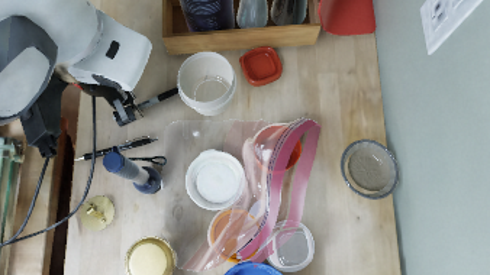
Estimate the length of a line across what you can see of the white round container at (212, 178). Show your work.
Physical size: about 9.6 cm
Opposite edges: (203, 208), (222, 152)
Size in pixels = sqrt((222 - 203)^2 + (208 - 152)^2) = 59 px
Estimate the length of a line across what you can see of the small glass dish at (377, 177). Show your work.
Physical size: about 9.8 cm
Opposite edges: (346, 146), (392, 192)
Size in pixels = sqrt((392 - 346)^2 + (192 - 146)^2) = 65 px
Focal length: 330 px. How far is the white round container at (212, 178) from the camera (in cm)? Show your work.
Depth = focal length * physical size / size in pixels = 330 * 9.6 / 59 = 53.7 cm
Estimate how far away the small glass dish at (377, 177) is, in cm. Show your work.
Depth = focal length * physical size / size in pixels = 330 * 9.8 / 65 = 49.8 cm
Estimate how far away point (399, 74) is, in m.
0.50
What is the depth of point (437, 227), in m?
0.42
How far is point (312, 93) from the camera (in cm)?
56.5
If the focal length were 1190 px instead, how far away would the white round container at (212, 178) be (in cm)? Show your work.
Depth = focal length * physical size / size in pixels = 1190 * 9.6 / 59 = 193.6 cm
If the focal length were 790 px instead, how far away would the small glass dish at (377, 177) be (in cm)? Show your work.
Depth = focal length * physical size / size in pixels = 790 * 9.8 / 65 = 119.1 cm
